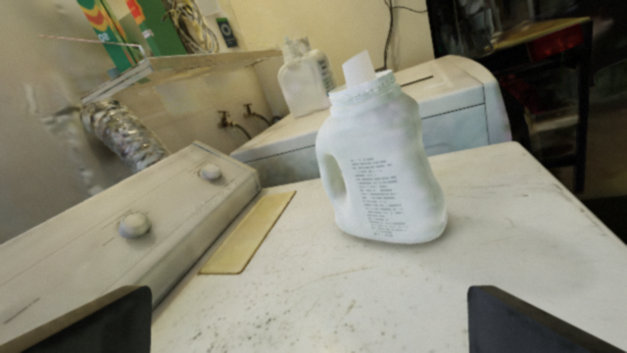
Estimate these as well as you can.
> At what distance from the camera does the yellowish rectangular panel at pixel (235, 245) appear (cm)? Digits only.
42.7
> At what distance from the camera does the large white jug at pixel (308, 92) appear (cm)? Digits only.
85.4
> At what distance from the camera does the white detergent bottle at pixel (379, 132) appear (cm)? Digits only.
23.6
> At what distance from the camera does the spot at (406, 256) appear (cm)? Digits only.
28.1
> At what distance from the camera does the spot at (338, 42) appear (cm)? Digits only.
121.9
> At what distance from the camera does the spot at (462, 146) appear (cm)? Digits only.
52.5
